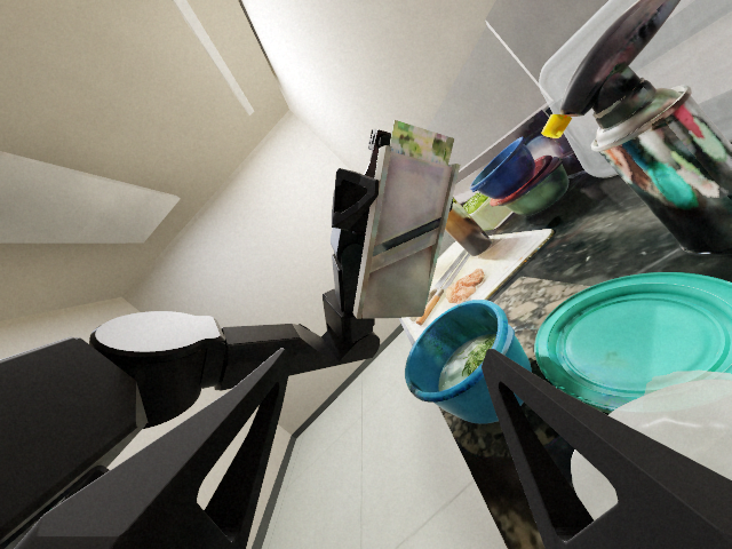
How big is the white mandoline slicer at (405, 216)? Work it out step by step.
True size ≈ 19.4 cm
Endpoints: (381, 317), (426, 129)
Size in the image = √((426 − 381)² + (317 − 129)²) = 193 px
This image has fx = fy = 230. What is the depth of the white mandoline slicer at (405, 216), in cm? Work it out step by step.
Depth = focal length × true size / size in the image = 230 × 19.4 / 193 = 23.1 cm
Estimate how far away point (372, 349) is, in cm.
55.9
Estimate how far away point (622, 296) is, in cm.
28.2
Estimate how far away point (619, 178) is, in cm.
49.4
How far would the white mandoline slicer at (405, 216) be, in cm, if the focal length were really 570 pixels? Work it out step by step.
Depth = focal length × true size / size in the image = 570 × 19.4 / 193 = 57.3 cm
